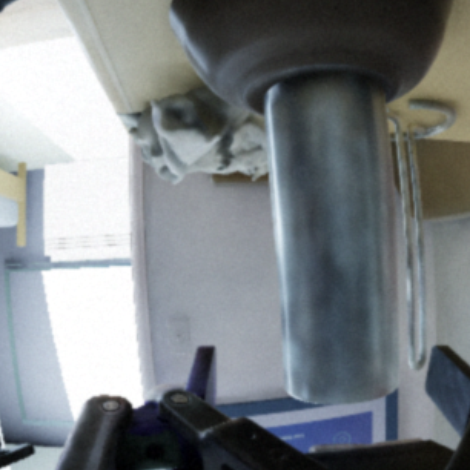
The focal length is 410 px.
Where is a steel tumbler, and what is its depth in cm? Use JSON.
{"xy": [321, 358], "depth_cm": 21.7}
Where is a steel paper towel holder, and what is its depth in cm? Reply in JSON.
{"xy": [423, 334], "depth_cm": 47.5}
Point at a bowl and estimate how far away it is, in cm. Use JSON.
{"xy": [263, 6], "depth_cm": 18.2}
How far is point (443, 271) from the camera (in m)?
1.315
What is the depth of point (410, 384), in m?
1.349
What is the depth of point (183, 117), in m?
0.333
